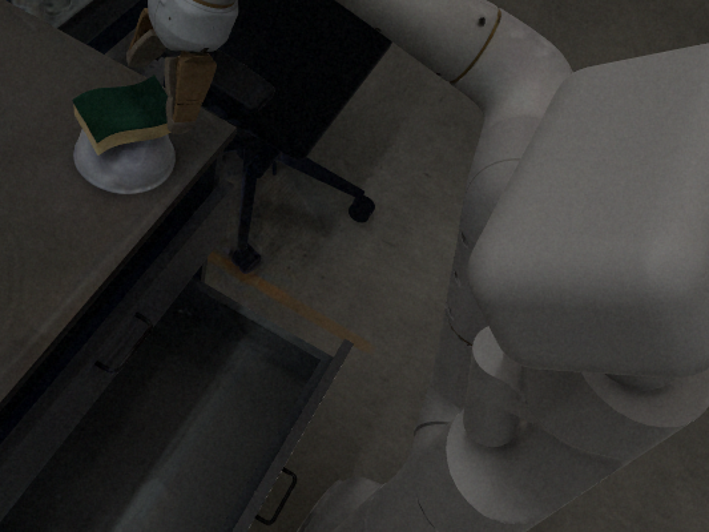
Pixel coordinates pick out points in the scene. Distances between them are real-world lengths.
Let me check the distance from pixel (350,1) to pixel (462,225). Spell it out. two hundred forty millimetres
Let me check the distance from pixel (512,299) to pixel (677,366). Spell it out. ninety-two millimetres
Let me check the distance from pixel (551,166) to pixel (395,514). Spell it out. five hundred seventy-eight millimetres
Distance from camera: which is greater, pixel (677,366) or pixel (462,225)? pixel (462,225)
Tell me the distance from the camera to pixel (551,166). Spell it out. four hundred forty-nine millimetres
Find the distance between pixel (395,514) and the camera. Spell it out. eight hundred ninety-five millimetres
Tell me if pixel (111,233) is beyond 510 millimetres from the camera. yes
